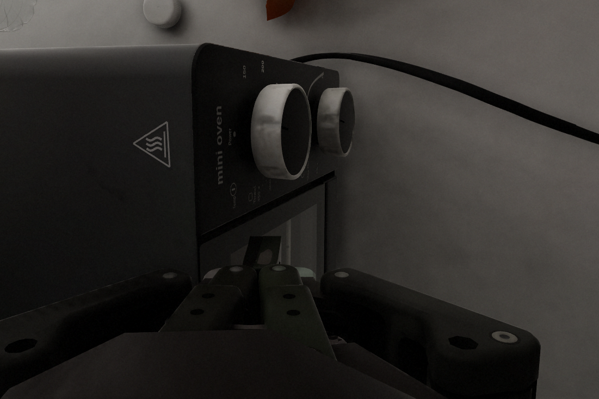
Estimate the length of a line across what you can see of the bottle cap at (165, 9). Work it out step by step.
Physical span ≈ 2.8 cm
Endpoints: (144, 2), (180, 15)
Apparent span = √((180 − 144)² + (15 − 2)²) = 38 px
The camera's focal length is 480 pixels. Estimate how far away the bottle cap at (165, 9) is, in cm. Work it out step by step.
Distance = focal length × physical span ÷ apparent span = 480 × 2.8 ÷ 38 = 35.4 cm
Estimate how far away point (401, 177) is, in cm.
35.5
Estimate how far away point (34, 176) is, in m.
0.185
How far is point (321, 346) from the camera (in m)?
0.089
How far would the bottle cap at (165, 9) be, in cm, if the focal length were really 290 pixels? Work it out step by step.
Distance = focal length × physical span ÷ apparent span = 290 × 2.8 ÷ 38 = 21.4 cm
